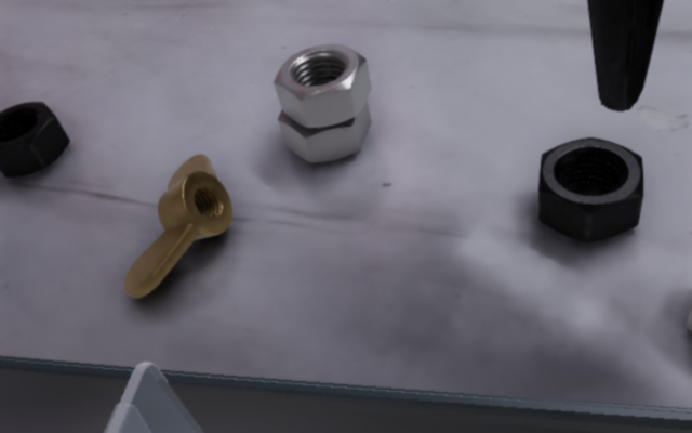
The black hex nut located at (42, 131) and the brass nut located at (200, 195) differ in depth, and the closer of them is the brass nut.
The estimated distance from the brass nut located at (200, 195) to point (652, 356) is 0.117 metres.
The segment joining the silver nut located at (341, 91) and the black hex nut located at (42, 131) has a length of 0.100 metres.
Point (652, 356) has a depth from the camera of 0.149 metres.
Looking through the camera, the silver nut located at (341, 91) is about 0.191 metres away.
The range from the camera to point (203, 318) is 0.177 metres.
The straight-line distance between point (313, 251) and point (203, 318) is 0.032 metres.
